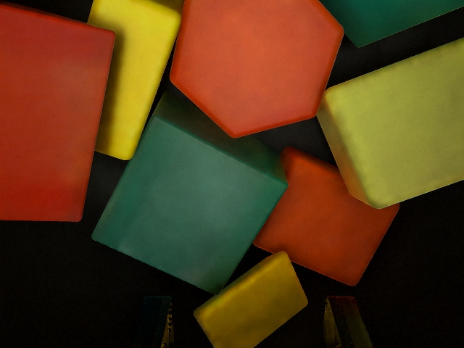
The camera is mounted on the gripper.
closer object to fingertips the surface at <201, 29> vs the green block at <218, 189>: The green block at <218, 189>
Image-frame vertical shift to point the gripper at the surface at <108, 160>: Up
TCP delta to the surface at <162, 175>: 21 millimeters left, then 38 millimeters up, then 10 millimeters forward
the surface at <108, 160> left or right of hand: Left
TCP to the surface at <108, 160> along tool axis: 36 millimeters
